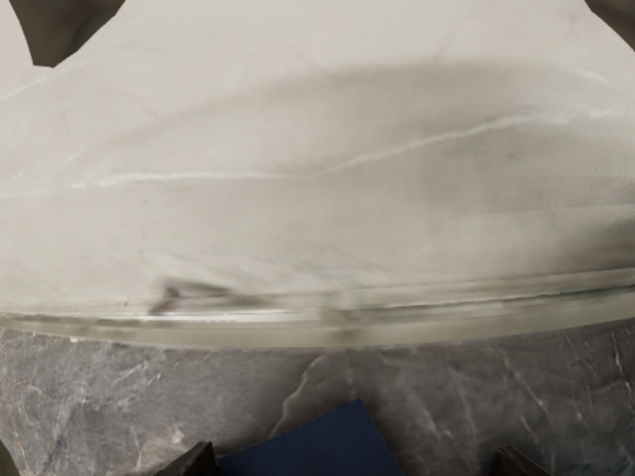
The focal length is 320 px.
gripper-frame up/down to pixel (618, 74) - Up by 124mm
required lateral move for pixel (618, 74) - Right
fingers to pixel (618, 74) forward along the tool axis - 15mm
